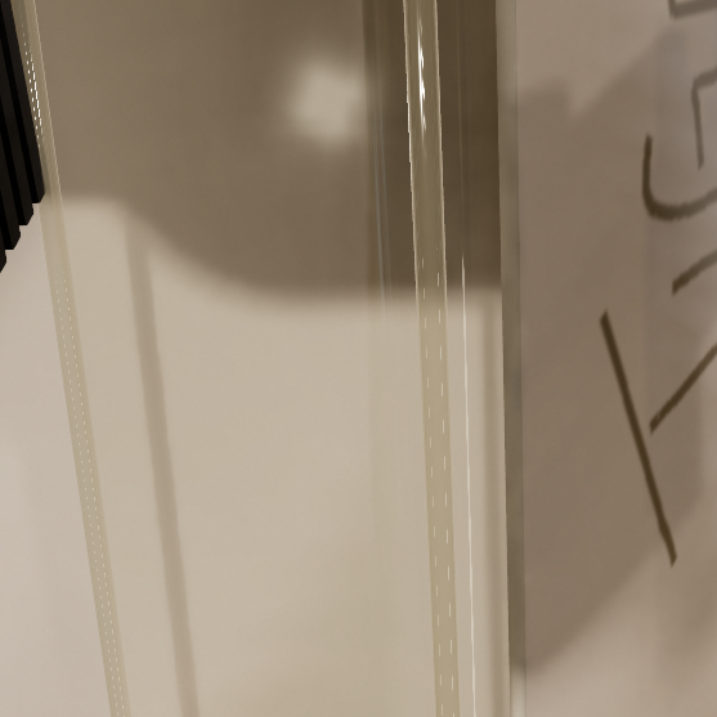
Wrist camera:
Would you say the point at (0, 183) is behind the point at (53, 379), depth-wise, from the camera's view? no
Which one is more distant from the lens: the point at (10, 247) or the point at (41, 612)? the point at (41, 612)
So how far away from us is the point at (45, 380) in this picture? Spell it out. fourteen centimetres
